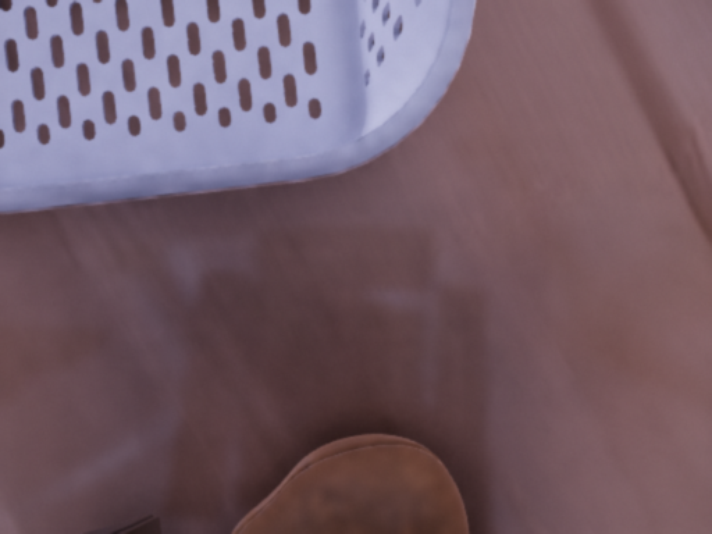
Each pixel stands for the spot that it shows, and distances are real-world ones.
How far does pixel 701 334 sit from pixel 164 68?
0.490 ft

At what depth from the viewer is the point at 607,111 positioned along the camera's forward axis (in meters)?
0.17

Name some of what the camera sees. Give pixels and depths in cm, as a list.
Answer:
- white basket [406,92]: 11.5 cm

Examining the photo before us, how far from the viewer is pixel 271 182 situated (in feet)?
0.28

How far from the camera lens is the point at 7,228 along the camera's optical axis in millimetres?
172

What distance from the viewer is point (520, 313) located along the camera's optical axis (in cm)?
17.5

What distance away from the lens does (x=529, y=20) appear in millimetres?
172

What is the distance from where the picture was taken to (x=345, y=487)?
141 millimetres

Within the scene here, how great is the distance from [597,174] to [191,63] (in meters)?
0.10

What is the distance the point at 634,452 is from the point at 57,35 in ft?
0.58

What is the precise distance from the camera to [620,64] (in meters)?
0.17

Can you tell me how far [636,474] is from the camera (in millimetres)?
177

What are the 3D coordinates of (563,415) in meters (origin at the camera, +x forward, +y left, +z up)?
(0.176, -0.053, -0.038)

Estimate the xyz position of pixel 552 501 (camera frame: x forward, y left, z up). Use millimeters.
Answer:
(177, -50, -60)
